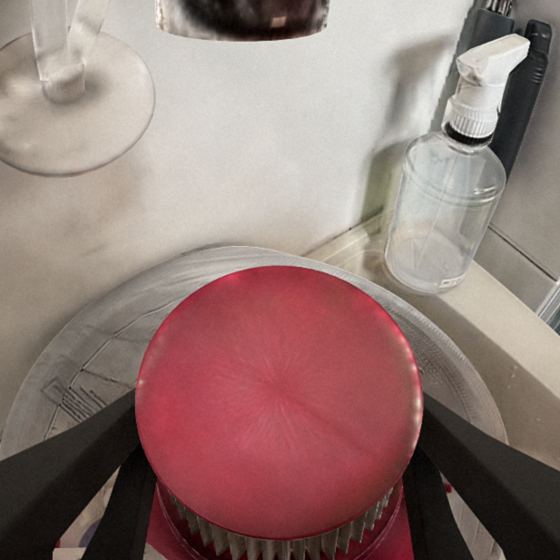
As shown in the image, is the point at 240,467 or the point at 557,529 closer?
the point at 557,529

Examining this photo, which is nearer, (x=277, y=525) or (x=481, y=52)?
(x=277, y=525)

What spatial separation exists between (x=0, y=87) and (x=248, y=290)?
6.0 centimetres

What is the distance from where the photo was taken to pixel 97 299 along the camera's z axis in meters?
0.261

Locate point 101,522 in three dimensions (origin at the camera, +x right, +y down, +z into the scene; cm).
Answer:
(-4.0, 5.3, 8.7)

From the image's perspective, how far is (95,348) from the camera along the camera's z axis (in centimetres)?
25.4

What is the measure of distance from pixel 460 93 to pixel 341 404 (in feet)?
0.866

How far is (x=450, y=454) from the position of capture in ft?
0.251

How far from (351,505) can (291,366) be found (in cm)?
2.5

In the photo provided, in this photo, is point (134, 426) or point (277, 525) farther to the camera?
point (134, 426)

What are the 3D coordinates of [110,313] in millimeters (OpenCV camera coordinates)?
(-100, 19, 256)

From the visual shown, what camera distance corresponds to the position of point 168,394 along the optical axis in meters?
0.072

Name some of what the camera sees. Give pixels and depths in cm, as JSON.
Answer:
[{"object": "dark grey handle", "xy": [489, 30], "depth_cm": 29.3}, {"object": "red vacuum filter", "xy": [254, 367], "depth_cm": 7.4}, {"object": "clear sink plug", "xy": [49, 129], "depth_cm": 7.0}, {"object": "clear spray bottle", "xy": [451, 185], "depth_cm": 29.1}]

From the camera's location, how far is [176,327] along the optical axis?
0.078m

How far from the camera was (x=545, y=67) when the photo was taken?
0.938 feet

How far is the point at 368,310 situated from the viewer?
8.0cm

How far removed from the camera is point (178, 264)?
27.6 cm
